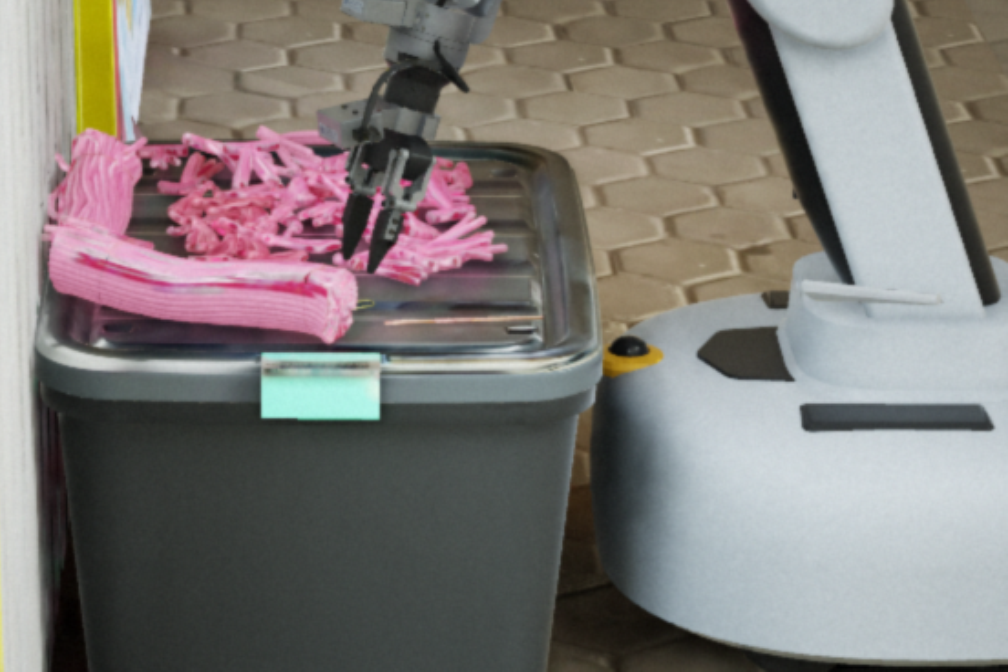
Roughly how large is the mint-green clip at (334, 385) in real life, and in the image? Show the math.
True size ≈ 10.3 cm
Endpoints: (261, 385), (379, 385)
Size in the image = 379 - 261 = 118 px
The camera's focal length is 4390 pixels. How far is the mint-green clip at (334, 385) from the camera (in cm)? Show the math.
Depth = focal length × true size / size in the image = 4390 × 10.3 / 118 = 383.2 cm
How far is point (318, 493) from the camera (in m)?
3.909
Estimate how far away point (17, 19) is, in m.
3.745
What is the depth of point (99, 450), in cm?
389.8
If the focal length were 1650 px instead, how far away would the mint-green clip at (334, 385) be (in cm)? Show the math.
Depth = focal length × true size / size in the image = 1650 × 10.3 / 118 = 144.0 cm
